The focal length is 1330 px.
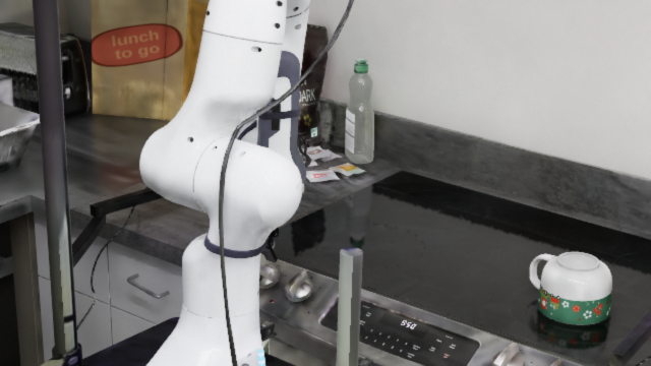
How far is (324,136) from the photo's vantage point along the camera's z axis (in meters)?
3.024

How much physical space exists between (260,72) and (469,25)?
104.1cm

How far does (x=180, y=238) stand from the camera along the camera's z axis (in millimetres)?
2519

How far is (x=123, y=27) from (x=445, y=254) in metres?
1.085

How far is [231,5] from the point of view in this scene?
1759 millimetres

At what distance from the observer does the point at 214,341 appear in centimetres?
186.4

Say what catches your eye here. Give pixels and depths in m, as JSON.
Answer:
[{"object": "stove knob", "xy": [302, 289], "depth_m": 2.316}, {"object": "dish soap bottle", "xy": [361, 128], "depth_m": 2.867}, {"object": "packets", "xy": [310, 176], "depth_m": 2.818}]

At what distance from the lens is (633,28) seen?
250.8 cm

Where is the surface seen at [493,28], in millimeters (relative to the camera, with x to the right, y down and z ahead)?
(341, -312, 2697)

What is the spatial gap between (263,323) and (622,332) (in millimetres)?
585

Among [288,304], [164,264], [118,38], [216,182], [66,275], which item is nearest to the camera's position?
[216,182]

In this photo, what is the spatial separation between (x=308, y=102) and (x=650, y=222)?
0.797 meters

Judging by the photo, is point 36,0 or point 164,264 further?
point 164,264

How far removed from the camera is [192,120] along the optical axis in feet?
5.909

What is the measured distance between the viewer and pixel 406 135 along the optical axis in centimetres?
287.7

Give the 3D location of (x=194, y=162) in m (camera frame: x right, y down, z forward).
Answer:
(-0.177, -0.028, 1.800)

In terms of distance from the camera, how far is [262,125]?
6.669ft
